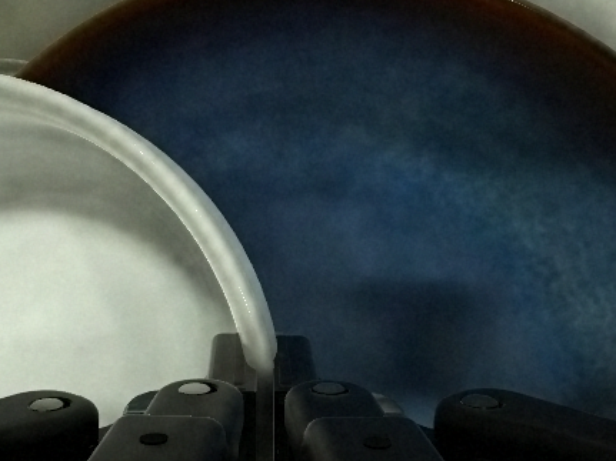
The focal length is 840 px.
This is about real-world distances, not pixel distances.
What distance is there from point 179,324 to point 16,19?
0.108 m

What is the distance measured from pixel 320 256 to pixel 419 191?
3.0 centimetres

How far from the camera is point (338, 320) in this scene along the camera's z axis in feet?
0.705

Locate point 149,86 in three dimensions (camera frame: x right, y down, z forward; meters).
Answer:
(-0.040, -0.036, 0.209)

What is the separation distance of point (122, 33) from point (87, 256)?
0.181 feet

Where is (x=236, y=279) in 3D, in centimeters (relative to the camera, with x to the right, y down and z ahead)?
(-1.1, 0.8, 13.1)

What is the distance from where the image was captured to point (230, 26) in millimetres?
198

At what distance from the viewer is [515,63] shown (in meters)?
0.186

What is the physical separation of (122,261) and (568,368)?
0.352 feet

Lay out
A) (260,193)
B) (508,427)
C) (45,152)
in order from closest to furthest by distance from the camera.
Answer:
(508,427) < (45,152) < (260,193)

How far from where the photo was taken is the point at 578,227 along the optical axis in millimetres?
197

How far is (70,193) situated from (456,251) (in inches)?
3.64

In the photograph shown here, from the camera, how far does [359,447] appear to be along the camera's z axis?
82 mm

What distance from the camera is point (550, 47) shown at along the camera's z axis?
0.179m

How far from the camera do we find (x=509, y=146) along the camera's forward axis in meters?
0.197

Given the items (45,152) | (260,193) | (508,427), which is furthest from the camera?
(260,193)

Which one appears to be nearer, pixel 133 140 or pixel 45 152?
pixel 133 140

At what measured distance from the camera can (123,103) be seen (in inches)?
8.30

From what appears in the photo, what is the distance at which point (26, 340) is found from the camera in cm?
18.7

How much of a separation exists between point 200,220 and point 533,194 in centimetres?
9.7

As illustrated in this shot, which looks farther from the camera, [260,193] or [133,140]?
[260,193]

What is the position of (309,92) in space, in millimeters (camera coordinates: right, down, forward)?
(0, -34, 205)
